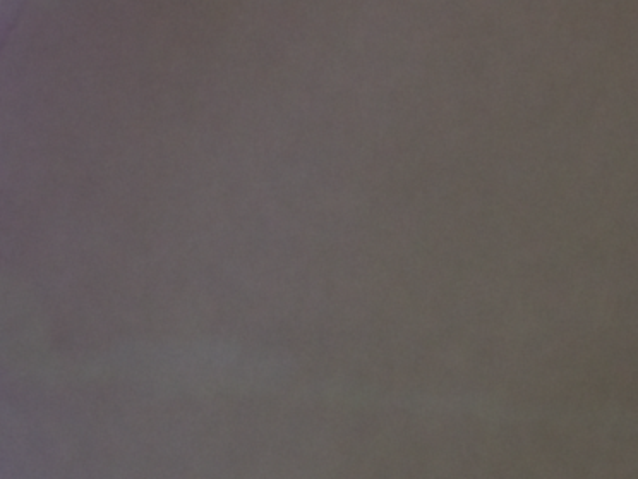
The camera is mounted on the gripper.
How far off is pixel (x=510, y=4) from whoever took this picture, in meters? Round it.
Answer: 0.33 m.
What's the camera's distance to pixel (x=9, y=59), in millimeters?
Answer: 374 mm.
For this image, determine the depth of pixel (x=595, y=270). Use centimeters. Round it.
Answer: 29 cm.
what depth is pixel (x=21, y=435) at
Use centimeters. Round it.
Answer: 32 cm.
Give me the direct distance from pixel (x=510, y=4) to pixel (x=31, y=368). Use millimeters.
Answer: 154 mm.
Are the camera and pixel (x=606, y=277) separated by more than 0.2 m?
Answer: Yes.
